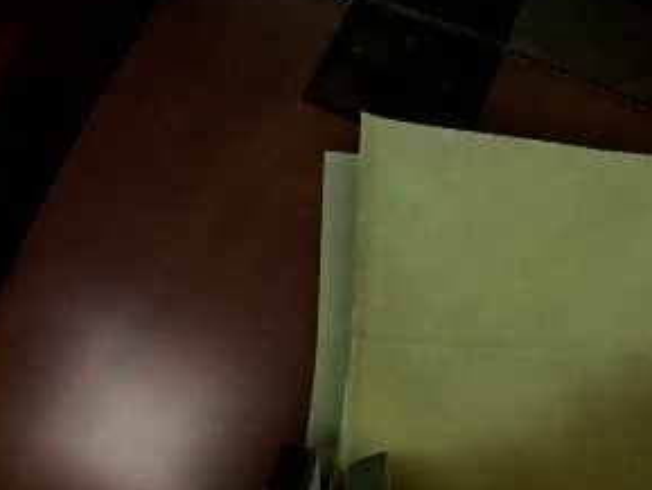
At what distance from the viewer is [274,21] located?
153 mm

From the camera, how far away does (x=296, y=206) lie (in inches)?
5.59

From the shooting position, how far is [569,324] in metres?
0.122

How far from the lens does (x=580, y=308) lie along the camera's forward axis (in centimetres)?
12.2

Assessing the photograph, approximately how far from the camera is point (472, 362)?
11.9 centimetres

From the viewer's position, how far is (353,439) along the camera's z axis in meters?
0.106

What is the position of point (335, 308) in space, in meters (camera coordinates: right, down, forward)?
(0.002, 0.014, 0.135)

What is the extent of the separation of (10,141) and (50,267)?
80.2 centimetres

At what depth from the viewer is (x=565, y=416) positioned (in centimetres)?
11.7

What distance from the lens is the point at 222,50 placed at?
15.3 cm

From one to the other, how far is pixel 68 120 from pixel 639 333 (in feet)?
3.213

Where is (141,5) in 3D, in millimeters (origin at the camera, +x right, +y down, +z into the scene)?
(-335, -411, 957)

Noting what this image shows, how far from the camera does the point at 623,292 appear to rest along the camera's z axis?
4.85 inches

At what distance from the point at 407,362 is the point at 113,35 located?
973 mm

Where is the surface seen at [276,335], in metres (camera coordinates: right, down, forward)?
(-0.011, 0.021, 0.136)
